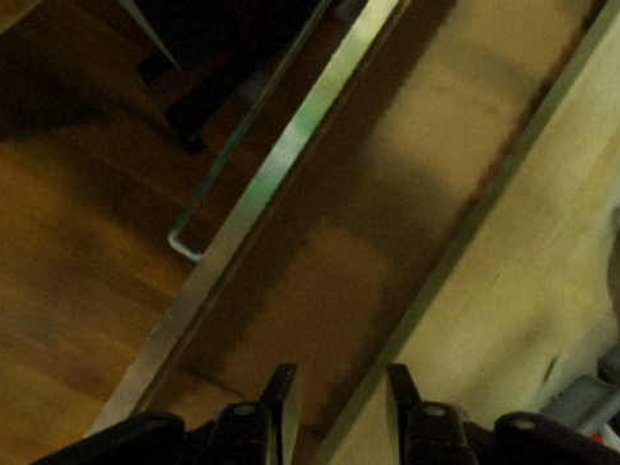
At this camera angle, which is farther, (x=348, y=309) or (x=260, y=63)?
(x=260, y=63)

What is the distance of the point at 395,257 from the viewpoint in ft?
1.581

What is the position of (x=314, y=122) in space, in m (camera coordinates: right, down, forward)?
(0.004, -0.079, 0.285)

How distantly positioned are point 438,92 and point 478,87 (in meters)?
0.053

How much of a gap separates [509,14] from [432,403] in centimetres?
52.5

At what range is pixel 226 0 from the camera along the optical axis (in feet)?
2.543

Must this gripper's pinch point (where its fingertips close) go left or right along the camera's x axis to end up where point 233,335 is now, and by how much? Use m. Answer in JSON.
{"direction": "left", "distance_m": 0.099}

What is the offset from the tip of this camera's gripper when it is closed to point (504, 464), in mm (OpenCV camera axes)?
(29, -7, -58)

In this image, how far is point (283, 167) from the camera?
0.939 feet

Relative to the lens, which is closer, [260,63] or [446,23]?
[446,23]

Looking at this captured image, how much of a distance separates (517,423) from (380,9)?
0.926ft

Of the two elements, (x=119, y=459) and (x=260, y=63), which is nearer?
(x=119, y=459)

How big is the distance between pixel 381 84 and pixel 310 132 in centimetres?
21.5

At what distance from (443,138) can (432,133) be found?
0.054 ft

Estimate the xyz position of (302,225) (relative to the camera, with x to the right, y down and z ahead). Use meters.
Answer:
(-0.007, -0.008, 0.465)

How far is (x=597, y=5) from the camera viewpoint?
0.474 metres

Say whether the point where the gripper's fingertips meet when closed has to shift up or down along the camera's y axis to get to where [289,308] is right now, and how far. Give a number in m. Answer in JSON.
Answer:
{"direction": "down", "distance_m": 0.035}

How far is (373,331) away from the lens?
48.9 cm

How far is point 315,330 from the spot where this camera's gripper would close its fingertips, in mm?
350

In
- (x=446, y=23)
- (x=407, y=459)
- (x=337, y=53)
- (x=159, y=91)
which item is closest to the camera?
(x=407, y=459)

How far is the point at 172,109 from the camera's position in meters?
0.968

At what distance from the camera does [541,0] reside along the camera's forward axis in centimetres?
46.6

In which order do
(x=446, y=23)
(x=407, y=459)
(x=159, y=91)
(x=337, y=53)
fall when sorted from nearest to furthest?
(x=407, y=459) < (x=337, y=53) < (x=446, y=23) < (x=159, y=91)

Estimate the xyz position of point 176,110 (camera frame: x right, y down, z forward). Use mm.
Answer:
(-310, -286, 969)

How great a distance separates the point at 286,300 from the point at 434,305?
24.6cm

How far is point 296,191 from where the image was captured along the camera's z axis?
460 mm

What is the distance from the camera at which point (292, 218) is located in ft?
1.519
